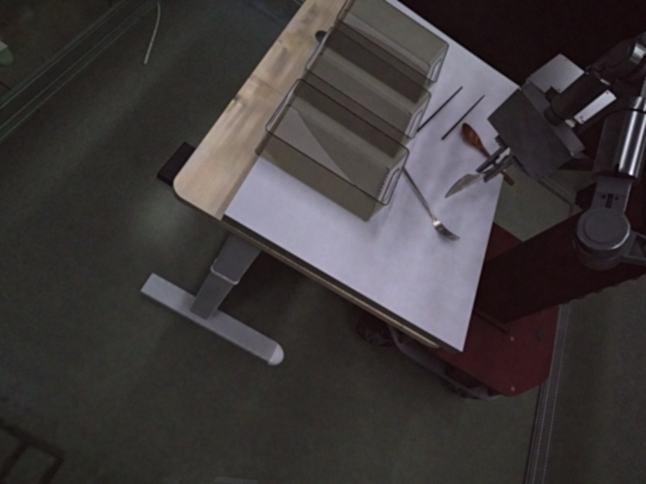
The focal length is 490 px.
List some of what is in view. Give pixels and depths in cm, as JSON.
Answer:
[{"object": "smoky plastic basket", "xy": [338, 170], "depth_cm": 96.4}, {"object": "silver knife", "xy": [462, 185], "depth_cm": 90.8}, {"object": "brown wooden spoon", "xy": [475, 141], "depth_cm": 116.3}, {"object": "silver fork", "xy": [439, 225], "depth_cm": 101.4}]

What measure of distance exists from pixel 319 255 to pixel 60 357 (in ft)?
2.57

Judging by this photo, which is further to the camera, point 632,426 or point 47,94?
point 632,426

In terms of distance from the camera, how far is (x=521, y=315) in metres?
1.32

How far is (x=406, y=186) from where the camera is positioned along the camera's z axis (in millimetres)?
1023

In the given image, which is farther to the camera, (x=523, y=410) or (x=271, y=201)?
(x=523, y=410)

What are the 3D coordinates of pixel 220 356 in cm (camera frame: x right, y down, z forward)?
(-28.7, 32.3, 137.2)

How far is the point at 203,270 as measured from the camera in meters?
1.45

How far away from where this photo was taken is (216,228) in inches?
59.50

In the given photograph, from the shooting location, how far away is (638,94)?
0.68 meters

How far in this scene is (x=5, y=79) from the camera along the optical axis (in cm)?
142.3

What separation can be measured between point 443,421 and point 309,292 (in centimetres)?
60.3

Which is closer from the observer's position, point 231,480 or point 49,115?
point 231,480

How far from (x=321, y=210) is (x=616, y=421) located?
166.3cm

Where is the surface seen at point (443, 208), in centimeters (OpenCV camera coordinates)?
(25.7, -7.0, 104.0)

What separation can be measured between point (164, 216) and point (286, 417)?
0.69 meters

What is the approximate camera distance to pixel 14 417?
113.6 cm

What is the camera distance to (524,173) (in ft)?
7.21
